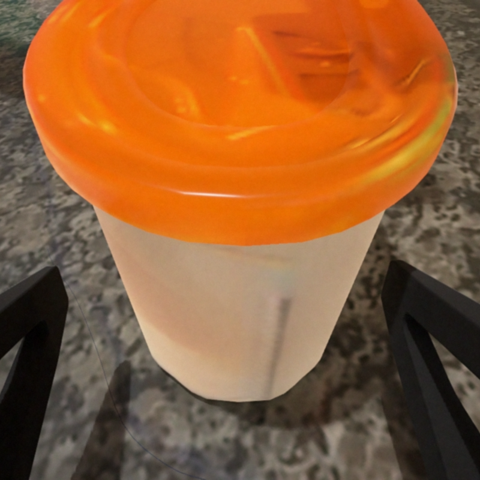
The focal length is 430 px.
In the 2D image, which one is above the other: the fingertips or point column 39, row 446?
the fingertips

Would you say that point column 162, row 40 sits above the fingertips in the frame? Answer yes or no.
yes

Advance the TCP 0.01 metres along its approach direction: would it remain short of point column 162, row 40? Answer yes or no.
yes

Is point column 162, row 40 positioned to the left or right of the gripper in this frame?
left

